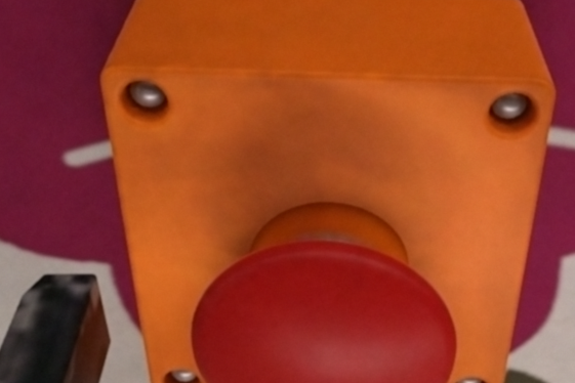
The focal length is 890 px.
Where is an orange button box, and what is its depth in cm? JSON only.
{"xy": [306, 262], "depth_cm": 13.0}
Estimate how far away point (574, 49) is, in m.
0.204
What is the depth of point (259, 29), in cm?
14.9
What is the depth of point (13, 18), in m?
0.195
